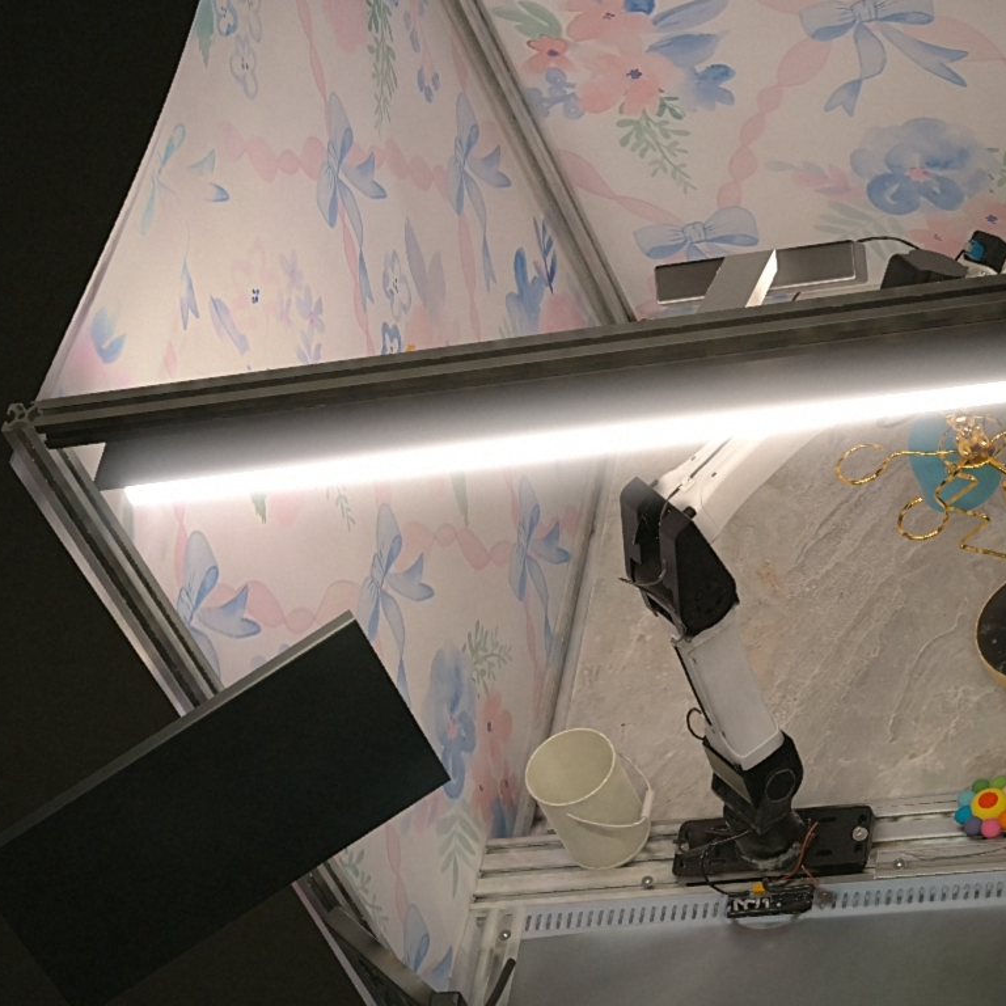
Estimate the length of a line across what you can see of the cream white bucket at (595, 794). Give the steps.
Real size ≈ 14.5 cm
Edge pixels: (555, 734), (633, 857)
Size in pixels = √((633 − 555)² + (857 − 734)²) = 146 px
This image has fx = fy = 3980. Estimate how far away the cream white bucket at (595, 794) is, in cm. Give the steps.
Distance from the camera = focal length × real size ÷ size in pixels = 3980 × 14.5 ÷ 146 = 395.3 cm
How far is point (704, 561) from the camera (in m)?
3.60
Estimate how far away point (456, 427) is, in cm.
307.3
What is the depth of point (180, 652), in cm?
338.4
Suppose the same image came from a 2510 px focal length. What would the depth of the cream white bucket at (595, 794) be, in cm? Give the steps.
Distance from the camera = focal length × real size ÷ size in pixels = 2510 × 14.5 ÷ 146 = 249.3 cm
